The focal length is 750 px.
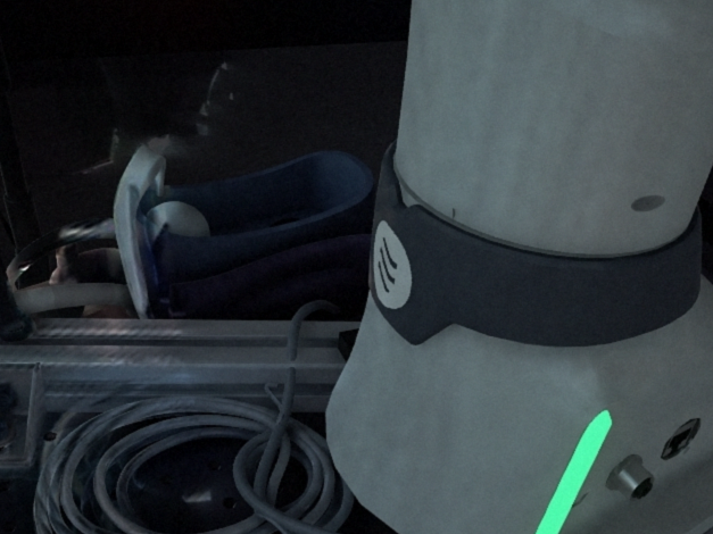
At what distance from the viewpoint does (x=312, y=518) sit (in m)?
0.358

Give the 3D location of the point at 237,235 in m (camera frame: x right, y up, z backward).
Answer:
(-0.077, 0.020, -0.482)

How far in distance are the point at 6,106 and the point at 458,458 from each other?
36.8 cm

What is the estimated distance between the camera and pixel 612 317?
9.84 inches

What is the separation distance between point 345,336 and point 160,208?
154 mm

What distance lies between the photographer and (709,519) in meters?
0.324

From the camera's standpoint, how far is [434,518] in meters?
0.302

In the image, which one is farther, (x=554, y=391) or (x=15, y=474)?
(x=15, y=474)

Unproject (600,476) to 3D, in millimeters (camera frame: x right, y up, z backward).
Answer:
(95, -82, -294)

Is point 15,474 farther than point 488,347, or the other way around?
point 15,474

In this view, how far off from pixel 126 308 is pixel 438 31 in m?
0.314

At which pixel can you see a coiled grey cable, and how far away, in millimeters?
(73, 445), 376 millimeters

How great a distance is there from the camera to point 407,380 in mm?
289

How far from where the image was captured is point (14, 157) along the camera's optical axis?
1.614 feet

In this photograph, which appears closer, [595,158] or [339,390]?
[595,158]

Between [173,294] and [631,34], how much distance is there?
12.13 inches

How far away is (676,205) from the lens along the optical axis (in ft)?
0.783

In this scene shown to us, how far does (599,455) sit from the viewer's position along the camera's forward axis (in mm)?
282
